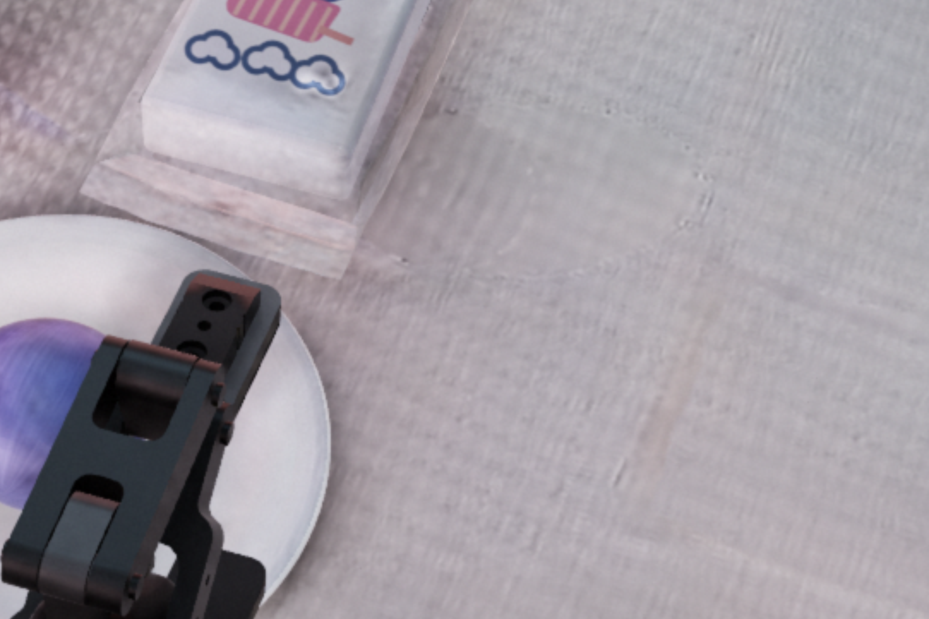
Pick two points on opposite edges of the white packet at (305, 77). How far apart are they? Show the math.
Real size: about 9.1 cm
Endpoints: (176, 13), (413, 130)
Size in the image = sqrt((413 - 176)^2 + (130 - 13)^2) = 264 px
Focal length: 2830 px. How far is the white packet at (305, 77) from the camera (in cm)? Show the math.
Depth = focal length * real size / size in the image = 2830 * 9.1 / 264 = 97.5 cm
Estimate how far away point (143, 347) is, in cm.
56.4
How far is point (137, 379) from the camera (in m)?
0.561
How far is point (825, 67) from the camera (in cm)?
102.8
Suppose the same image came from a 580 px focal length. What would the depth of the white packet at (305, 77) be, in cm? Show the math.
Depth = focal length * real size / size in the image = 580 * 9.1 / 264 = 20.0 cm
